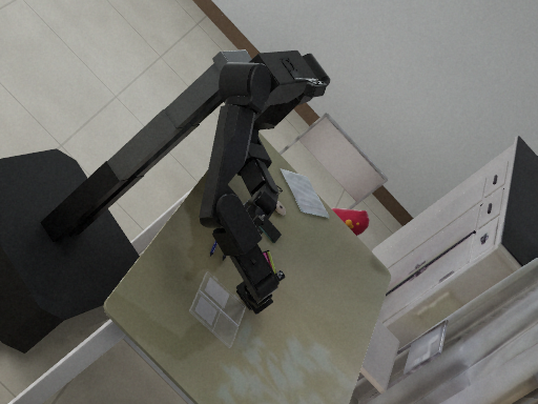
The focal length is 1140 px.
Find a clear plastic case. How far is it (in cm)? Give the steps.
Position in the image: (206, 309)
Edges: (198, 290), (238, 327)
Size in pixels = √((238 - 198)² + (327 - 290)²) = 54 px
Physical size ≈ 16.3 cm
Depth = focal length × physical size / size in pixels = 1140 × 16.3 / 54 = 344.1 cm
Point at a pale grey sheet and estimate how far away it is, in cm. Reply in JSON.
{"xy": [306, 189], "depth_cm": 415.3}
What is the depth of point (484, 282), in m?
4.69
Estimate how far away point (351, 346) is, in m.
3.75
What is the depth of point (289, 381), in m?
3.36
